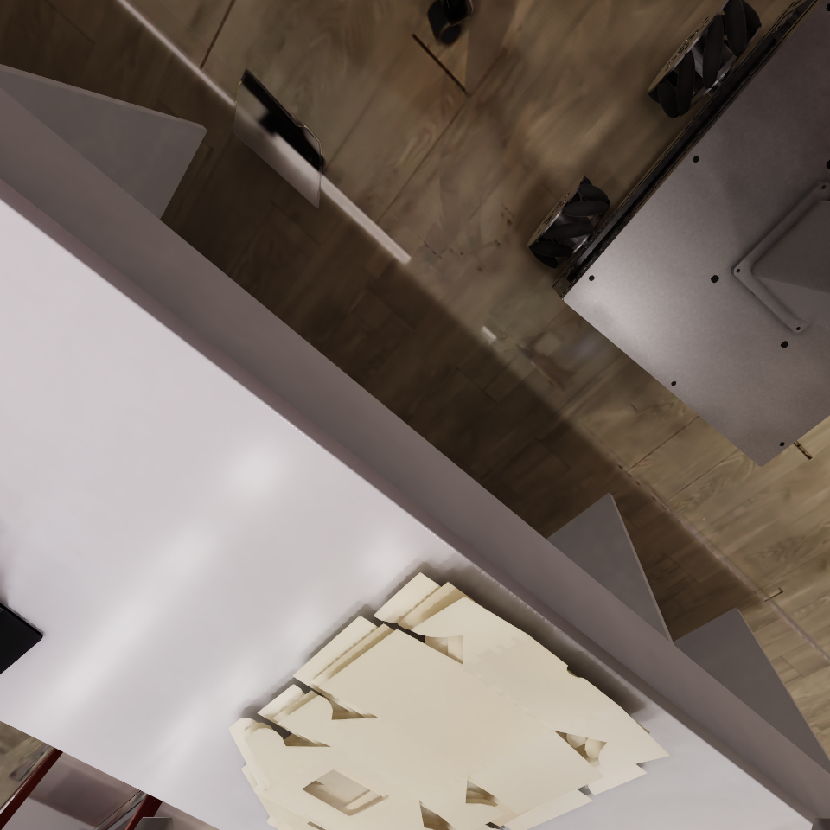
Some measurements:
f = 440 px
Estimate the gripper-frame move that brings the fingertips to the point at x=42, y=248. 30.0 cm left, 12.9 cm up and 26.7 cm forward to reach the point at x=42, y=248.
How far to the side of the end effector does the point at x=61, y=283 lie? Roughly 29.5 cm left for the point at x=61, y=283.
How far should I advance the hand so its fingertips are level with the loose box blank at x=314, y=664? 31.5 cm or so.
Would the gripper have to move left or right to meet the loose box blank at x=314, y=664? Easy: left.
How far is the cream box blank at x=440, y=699 displaced sideways from the gripper fingers? It comes to 2.2 cm left.
